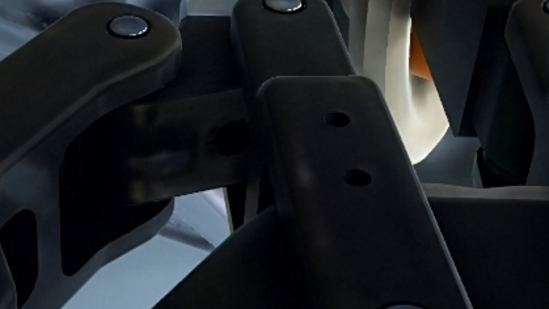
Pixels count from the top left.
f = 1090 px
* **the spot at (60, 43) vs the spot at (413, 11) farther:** the spot at (413, 11)
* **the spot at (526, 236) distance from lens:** 100 mm
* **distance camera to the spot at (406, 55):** 188 mm
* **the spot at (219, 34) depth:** 132 mm
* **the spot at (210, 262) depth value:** 95 mm
